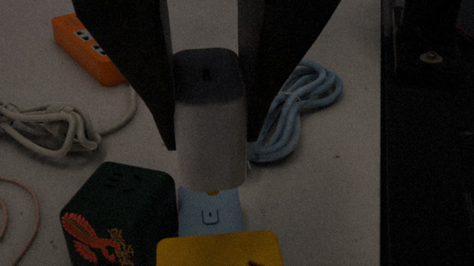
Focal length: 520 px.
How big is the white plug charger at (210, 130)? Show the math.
Real size: about 6.0 cm
Edges: (210, 48), (211, 195)
Size in the image = sqrt((211 - 210)^2 + (195 - 48)^2) = 147 px
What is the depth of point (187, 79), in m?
0.195
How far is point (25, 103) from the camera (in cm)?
54.3
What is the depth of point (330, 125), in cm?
50.4
